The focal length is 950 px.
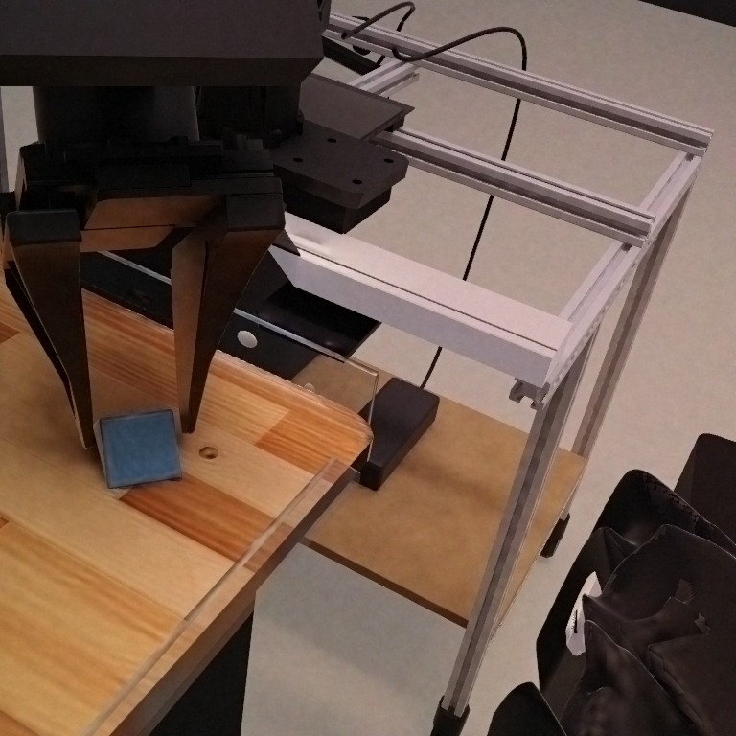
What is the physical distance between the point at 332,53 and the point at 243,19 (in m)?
2.033

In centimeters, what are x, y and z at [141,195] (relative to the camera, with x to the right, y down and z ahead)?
(-7.1, -5.4, 29.9)

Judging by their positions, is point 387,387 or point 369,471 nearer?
point 369,471

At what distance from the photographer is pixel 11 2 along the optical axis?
24.3cm

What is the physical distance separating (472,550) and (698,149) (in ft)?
1.340

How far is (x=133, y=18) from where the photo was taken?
0.835ft

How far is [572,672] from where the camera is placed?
1.544ft

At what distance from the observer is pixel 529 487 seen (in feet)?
2.285

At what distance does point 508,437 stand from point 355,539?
0.239 metres

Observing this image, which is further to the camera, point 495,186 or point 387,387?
point 387,387

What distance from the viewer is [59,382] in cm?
42.2

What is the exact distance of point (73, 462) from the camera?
15.12 inches

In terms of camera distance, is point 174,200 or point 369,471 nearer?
point 174,200

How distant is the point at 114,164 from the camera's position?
0.304 m

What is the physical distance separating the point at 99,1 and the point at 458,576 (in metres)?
0.686

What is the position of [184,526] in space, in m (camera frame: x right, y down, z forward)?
(-0.071, 0.061, 0.365)

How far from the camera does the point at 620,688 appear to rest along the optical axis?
12.84 inches

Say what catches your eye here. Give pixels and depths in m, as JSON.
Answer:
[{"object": "blue block", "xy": [137, 460], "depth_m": 0.379}]
